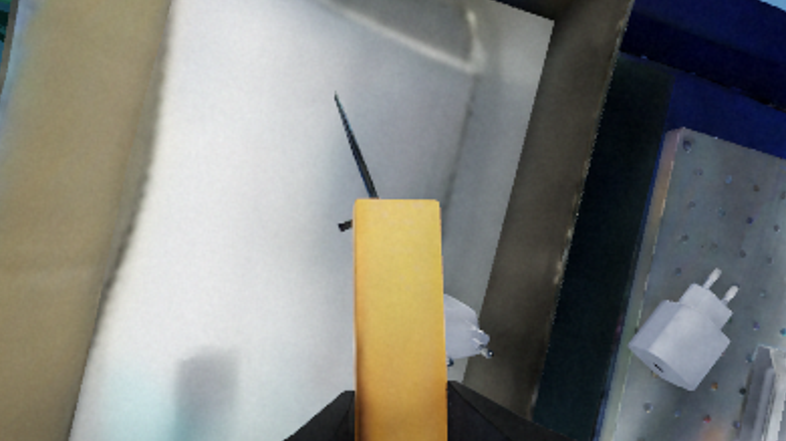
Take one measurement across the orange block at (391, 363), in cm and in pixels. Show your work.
True size ≈ 2.3 cm
Endpoints: (353, 363), (445, 363)
Size in the image = 445 − 353 = 92 px
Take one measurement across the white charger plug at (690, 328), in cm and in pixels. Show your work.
True size ≈ 6.5 cm
Endpoints: (655, 374), (716, 296)
Size in the image = √((716 − 655)² + (374 − 296)²) = 99 px
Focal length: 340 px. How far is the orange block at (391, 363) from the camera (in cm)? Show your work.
Depth = focal length × true size / size in the image = 340 × 2.3 / 92 = 8.5 cm
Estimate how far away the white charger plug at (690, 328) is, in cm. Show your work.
Depth = focal length × true size / size in the image = 340 × 6.5 / 99 = 22.3 cm
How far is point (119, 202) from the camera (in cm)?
17.9
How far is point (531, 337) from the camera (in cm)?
17.8
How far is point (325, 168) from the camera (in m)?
0.21
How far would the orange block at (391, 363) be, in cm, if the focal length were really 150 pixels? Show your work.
Depth = focal length × true size / size in the image = 150 × 2.3 / 92 = 3.8 cm
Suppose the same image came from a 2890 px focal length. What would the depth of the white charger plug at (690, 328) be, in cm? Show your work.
Depth = focal length × true size / size in the image = 2890 × 6.5 / 99 = 189.7 cm
